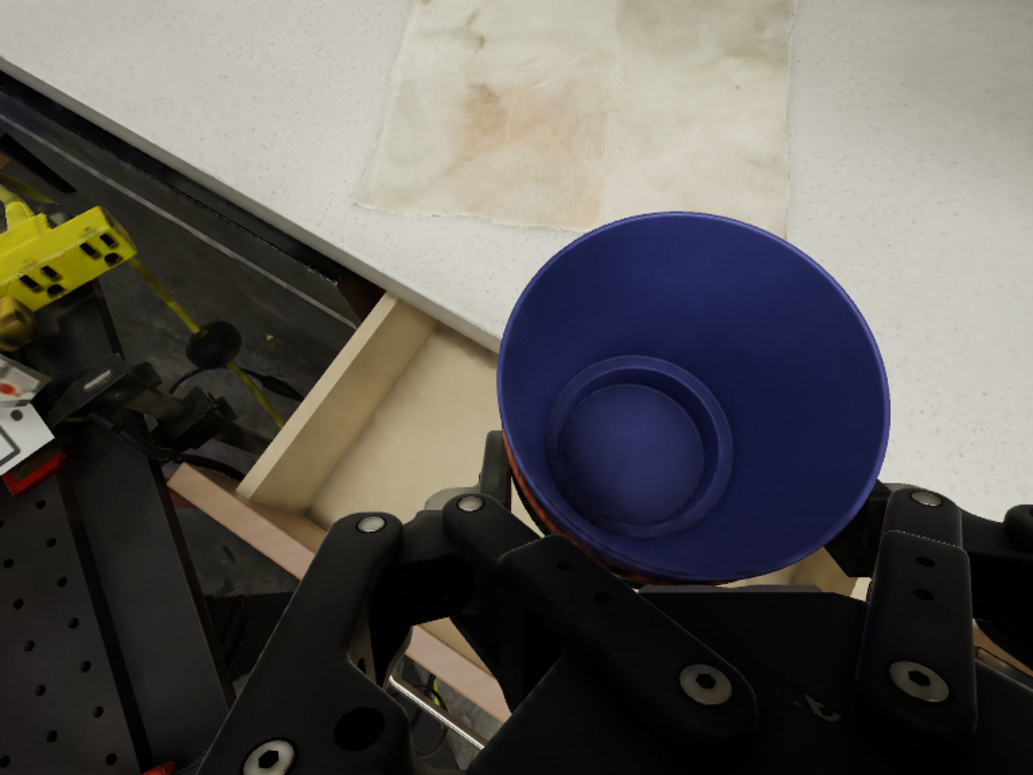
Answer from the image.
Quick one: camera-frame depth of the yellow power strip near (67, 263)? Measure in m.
about 0.376 m

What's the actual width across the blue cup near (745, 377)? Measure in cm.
about 7.9 cm

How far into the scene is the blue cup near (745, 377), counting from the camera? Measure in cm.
about 16.1 cm

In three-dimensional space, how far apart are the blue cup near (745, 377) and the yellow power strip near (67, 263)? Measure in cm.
about 42.0 cm

